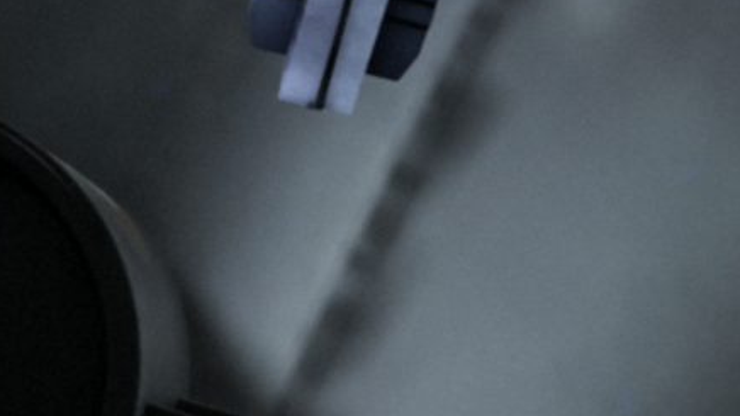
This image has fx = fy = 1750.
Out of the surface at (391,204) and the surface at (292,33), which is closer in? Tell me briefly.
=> The surface at (292,33) is closer.
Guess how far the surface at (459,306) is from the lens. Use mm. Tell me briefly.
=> About 364 millimetres.
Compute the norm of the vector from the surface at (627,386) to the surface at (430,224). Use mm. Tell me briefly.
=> I get 53 millimetres.
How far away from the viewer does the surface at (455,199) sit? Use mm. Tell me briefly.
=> About 366 millimetres.
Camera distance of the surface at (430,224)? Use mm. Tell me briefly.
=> Close to 365 millimetres.
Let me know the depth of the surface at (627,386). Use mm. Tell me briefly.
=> Somewhere near 363 millimetres.
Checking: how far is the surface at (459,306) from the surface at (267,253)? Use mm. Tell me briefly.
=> Close to 41 millimetres.
